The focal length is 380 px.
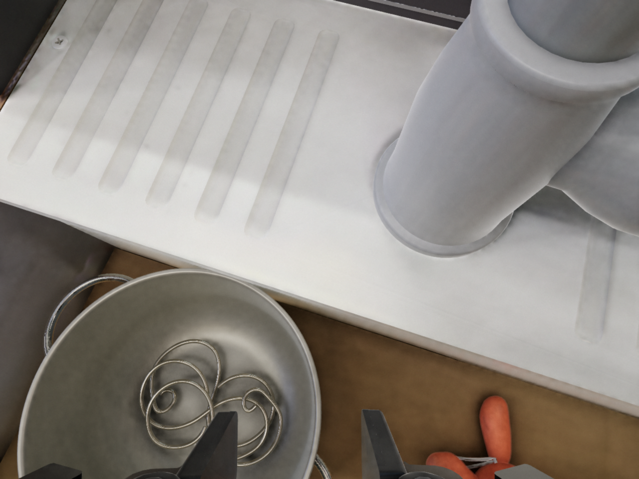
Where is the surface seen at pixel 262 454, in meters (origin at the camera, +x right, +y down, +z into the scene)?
(-0.028, 0.107, 0.192)

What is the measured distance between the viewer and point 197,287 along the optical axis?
0.626 feet

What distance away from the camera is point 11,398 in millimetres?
195

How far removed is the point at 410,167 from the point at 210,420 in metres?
0.174

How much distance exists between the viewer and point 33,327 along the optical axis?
195mm

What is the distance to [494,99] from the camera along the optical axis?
6.5 centimetres

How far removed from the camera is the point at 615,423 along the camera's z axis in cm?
19.8

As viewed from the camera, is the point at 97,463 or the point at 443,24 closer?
the point at 443,24

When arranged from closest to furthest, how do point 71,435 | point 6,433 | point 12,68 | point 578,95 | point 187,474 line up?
point 578,95 → point 187,474 → point 12,68 → point 71,435 → point 6,433

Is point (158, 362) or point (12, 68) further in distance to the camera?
point (158, 362)

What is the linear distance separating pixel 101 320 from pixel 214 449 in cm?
11.1

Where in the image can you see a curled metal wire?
(142, 402)

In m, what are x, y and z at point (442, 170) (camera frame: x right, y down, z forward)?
(0.027, -0.015, 0.086)

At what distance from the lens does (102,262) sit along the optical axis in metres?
0.233

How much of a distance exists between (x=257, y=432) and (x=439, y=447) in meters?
0.095

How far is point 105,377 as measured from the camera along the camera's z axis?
0.643 ft

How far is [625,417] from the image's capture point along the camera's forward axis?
0.652ft

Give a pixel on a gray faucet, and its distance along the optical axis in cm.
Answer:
[501,121], 6.7 cm

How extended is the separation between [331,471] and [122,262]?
6.66 inches
